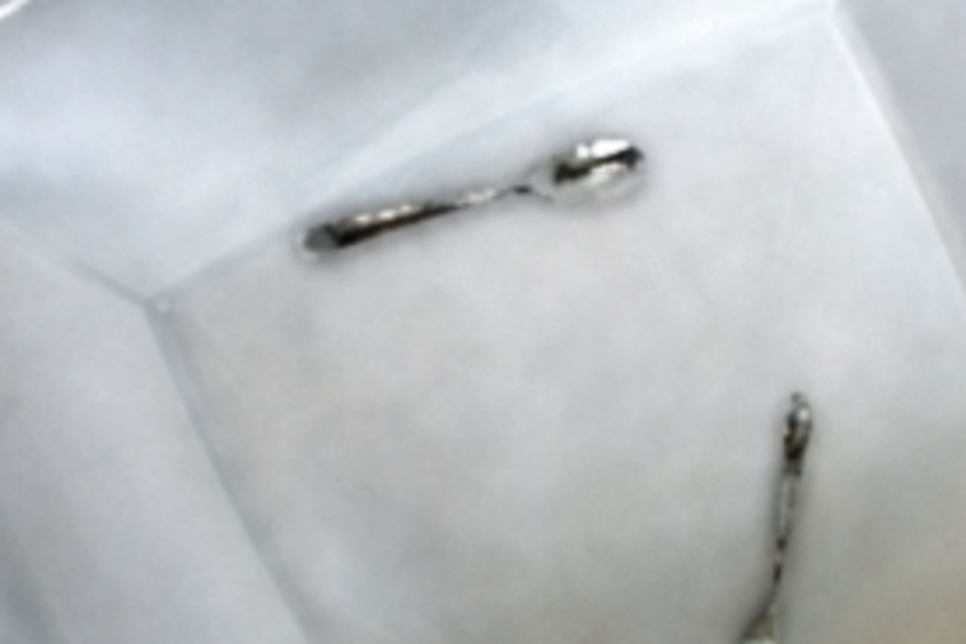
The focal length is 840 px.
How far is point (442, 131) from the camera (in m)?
0.370
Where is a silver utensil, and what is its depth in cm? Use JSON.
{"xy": [561, 180], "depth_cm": 40.7}
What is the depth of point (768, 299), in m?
0.436
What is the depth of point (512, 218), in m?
0.407
